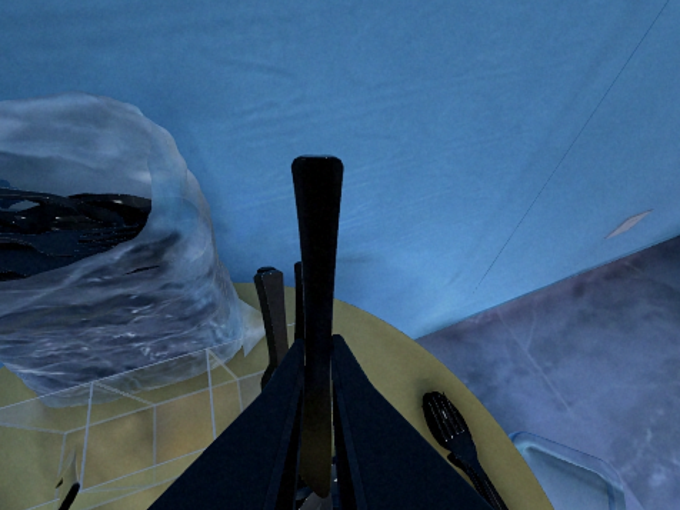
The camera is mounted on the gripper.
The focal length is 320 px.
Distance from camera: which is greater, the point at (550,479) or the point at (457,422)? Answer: I think the point at (550,479).
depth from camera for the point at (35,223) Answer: It's roughly 17.7 cm from the lens.
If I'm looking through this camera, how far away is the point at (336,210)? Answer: 8.6 cm.
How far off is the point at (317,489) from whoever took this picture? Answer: Roughly 15.3 cm from the viewpoint.
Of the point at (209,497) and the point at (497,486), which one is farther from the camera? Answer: The point at (497,486) is further.
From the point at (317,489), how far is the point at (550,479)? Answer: roughly 77.5 cm
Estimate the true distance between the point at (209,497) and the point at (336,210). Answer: roughly 6.5 cm
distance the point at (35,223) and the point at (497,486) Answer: I'd say 38.3 cm.
